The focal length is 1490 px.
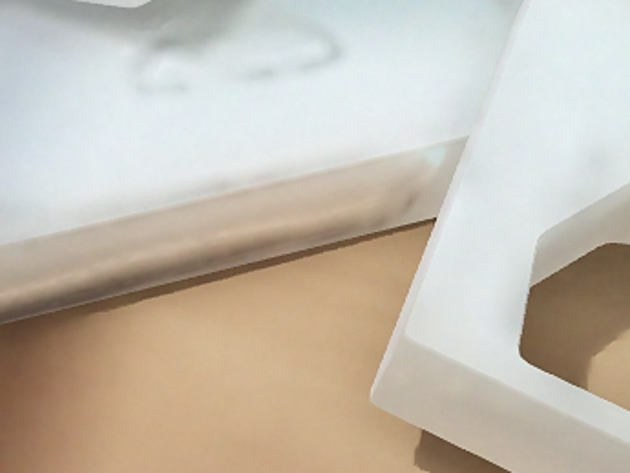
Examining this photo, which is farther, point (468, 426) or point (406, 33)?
point (406, 33)

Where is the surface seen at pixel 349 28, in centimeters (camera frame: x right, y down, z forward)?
(0.4, -2.6, 18.5)

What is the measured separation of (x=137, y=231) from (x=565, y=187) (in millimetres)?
48

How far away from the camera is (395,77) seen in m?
0.180

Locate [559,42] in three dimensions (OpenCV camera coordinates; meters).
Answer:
(0.027, -0.021, 0.165)

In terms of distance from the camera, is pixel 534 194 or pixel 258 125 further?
pixel 258 125

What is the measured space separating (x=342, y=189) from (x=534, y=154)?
2.8 centimetres

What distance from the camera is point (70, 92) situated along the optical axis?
0.176m

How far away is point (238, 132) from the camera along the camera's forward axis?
0.174 meters

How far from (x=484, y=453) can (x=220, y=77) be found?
5.7cm

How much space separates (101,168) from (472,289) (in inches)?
1.89

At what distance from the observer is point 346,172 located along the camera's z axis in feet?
0.566

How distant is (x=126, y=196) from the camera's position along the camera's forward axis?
16.7cm

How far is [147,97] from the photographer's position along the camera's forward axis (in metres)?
0.176

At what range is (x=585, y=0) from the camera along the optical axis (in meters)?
0.169

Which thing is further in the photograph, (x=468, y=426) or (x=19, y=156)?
(x=19, y=156)

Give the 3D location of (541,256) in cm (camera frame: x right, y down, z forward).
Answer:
(2.4, 0.2, 15.6)

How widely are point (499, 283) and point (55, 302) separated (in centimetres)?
5.5

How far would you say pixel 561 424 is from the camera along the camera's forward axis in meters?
0.141

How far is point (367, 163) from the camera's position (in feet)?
0.566
